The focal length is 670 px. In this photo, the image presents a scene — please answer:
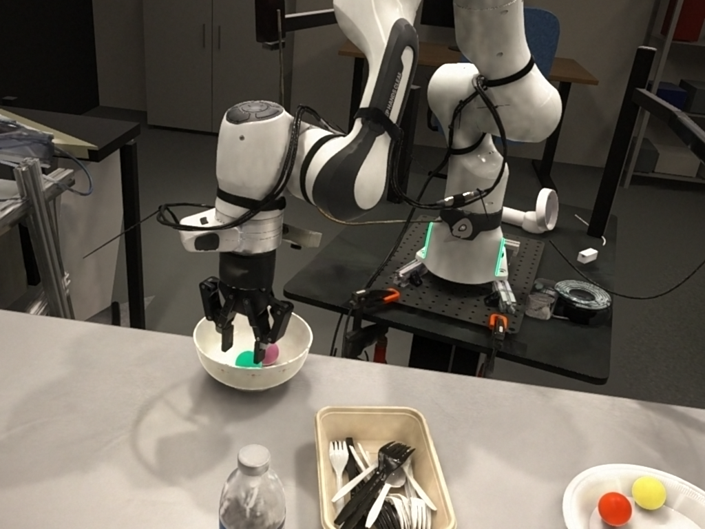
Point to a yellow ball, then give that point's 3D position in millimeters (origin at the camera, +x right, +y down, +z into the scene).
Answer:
(649, 493), at (374, 288, 847)

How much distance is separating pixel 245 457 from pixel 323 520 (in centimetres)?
18.4

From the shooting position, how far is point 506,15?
104.9cm

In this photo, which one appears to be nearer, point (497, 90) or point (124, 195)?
point (497, 90)

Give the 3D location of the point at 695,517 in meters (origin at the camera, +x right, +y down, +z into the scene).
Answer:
(0.434, 0.320, 0.853)

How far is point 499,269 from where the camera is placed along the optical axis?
52.94 inches

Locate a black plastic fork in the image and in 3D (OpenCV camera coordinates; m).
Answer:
(392, 516), at (0.046, 0.294, 0.786)

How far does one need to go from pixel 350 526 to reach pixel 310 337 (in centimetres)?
32.0

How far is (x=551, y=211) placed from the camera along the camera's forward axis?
66.00 inches

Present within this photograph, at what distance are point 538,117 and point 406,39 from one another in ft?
1.20

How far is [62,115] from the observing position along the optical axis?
2088mm

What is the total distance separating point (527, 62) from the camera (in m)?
1.11

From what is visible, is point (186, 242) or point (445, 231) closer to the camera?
point (186, 242)

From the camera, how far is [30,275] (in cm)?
261.8

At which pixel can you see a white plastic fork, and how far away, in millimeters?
(414, 508), 794 millimeters

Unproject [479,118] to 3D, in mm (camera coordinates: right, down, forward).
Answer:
(222, -254, 1175)

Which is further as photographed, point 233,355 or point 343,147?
point 233,355

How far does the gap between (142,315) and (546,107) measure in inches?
63.81

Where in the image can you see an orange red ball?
(613, 511)

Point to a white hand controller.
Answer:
[524, 220]

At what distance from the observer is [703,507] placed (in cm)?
85.4

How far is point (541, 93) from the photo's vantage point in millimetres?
1109
